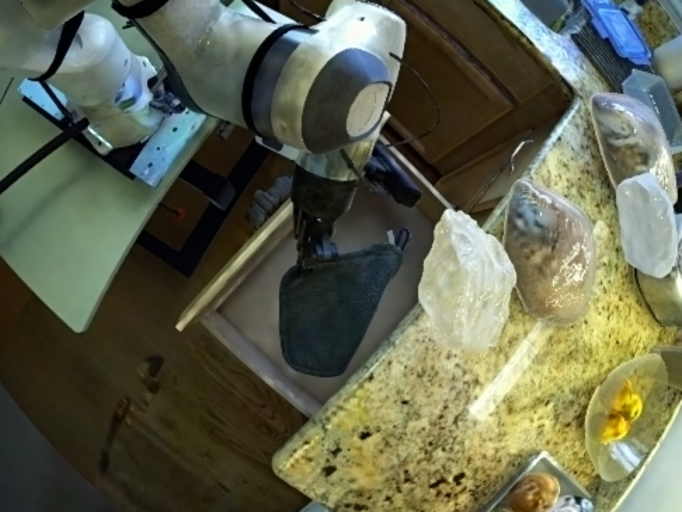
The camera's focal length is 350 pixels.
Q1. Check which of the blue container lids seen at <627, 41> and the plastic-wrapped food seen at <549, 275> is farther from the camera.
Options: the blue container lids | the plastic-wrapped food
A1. the blue container lids

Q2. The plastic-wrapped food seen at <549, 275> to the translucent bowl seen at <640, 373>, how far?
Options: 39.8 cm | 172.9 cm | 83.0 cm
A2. 39.8 cm

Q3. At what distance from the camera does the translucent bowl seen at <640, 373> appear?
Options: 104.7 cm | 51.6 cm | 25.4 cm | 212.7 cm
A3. 51.6 cm

